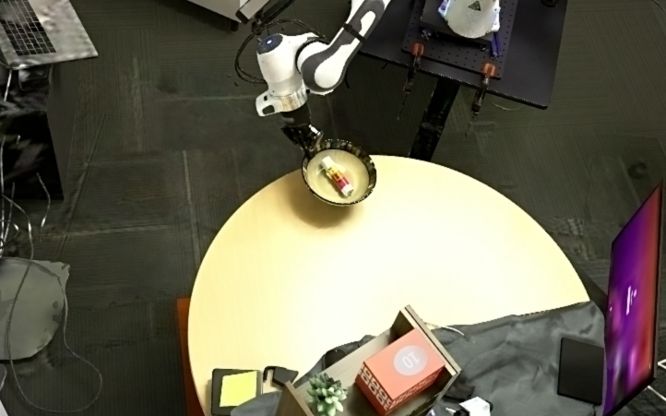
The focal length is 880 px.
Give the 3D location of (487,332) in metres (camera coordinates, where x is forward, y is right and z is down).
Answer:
(2.210, 0.385, 0.311)

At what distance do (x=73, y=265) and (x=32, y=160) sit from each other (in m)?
0.379

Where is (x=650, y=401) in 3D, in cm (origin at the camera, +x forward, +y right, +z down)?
(297.9, 106.1, 64.7)

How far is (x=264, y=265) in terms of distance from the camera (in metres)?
2.217

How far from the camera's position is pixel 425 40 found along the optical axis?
8.552 feet

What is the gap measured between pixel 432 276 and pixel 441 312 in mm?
102

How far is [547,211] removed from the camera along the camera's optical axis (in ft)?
10.919

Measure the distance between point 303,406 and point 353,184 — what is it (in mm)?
792

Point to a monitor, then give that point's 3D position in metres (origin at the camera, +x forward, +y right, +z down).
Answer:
(624, 358), at (2.217, 0.724, 0.374)

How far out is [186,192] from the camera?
10.317ft

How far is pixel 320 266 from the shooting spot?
7.348 ft

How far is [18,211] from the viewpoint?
300.6 centimetres

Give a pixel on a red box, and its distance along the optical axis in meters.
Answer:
(386, 391), 1.693 meters

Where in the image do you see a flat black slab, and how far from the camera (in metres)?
[575, 355], 2.200 metres

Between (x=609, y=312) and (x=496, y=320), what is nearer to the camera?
(x=496, y=320)

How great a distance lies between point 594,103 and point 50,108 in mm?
2176

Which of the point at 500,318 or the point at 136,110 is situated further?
the point at 136,110

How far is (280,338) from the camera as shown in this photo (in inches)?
83.48

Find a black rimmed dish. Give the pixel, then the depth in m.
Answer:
[349,162], 2.349 m

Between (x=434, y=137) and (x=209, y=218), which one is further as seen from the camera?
(x=209, y=218)

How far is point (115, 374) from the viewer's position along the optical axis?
2757 millimetres
